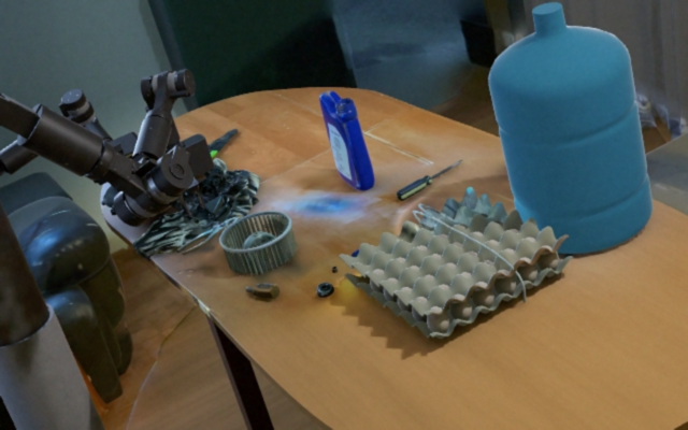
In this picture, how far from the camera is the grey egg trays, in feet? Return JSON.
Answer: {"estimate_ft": 7.2}
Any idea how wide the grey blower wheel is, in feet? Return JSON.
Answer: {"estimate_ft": 0.5}
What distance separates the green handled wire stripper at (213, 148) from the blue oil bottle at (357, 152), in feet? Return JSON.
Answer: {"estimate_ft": 1.9}
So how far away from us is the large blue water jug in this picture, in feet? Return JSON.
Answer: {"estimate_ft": 7.0}
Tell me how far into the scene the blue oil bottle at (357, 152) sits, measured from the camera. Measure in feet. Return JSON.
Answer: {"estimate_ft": 8.7}
